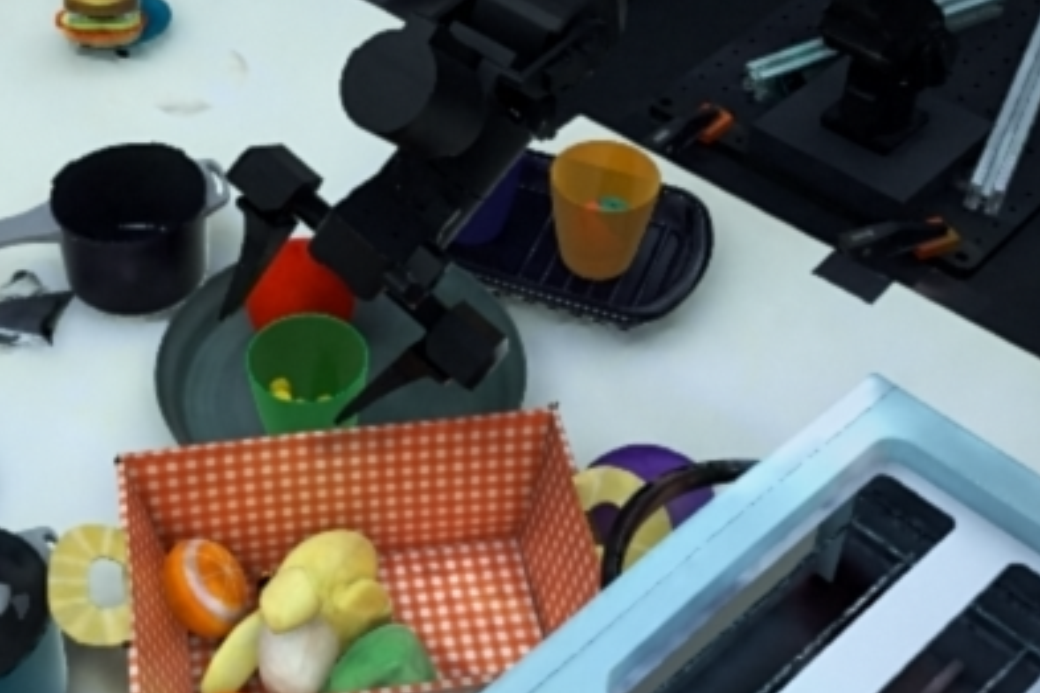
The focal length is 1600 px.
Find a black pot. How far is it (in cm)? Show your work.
Pixel: (152, 204)
Opposite edges: (68, 286), (115, 145)
Size in the image = √((115 − 68)² + (286 − 145)²) = 149 px
Physical size ≈ 11.1 cm
Distance = focal length × physical size ÷ size in the image = 1600 × 11.1 ÷ 149 = 119.2 cm
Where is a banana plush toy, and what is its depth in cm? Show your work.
Pixel: (303, 630)
Opposite edges: (261, 595), (334, 666)
Size in the image = √((334 − 261)² + (666 − 595)²) = 102 px
Physical size ≈ 5.7 cm
Distance = focal length × physical size ÷ size in the image = 1600 × 5.7 ÷ 102 = 89.4 cm
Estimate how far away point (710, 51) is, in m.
1.473
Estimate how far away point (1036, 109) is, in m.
1.327
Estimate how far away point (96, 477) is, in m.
1.057
